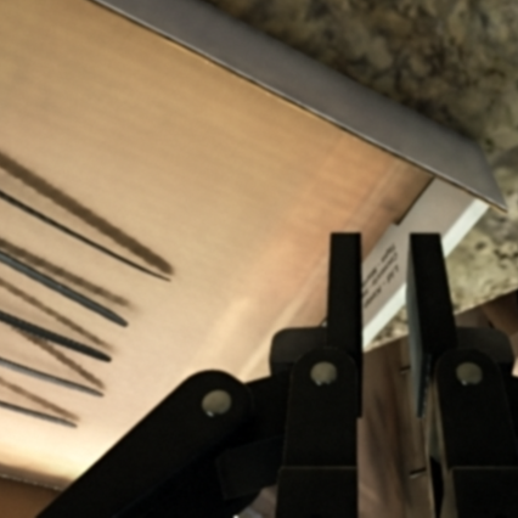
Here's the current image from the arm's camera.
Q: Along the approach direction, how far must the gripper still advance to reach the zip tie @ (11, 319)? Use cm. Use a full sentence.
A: In the gripper's forward direction, the gap from the tips to the zip tie @ (11, 319) measures 7.7 cm.
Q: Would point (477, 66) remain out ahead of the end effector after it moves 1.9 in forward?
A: yes
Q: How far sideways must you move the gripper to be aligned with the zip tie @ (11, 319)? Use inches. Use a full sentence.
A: In the left-right direction, the zip tie @ (11, 319) is displaced from the claw by 6.1 in to the left.
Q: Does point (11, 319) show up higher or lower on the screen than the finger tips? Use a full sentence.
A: Point (11, 319) is lower in the picture.
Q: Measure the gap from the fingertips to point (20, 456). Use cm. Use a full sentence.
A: The Euclidean distance from the gripper fingertips to point (20, 456) is 30.8 cm.
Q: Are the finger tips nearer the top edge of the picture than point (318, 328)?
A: Yes.
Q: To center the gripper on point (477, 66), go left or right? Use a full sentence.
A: Measured against the claw, point (477, 66) lies right.
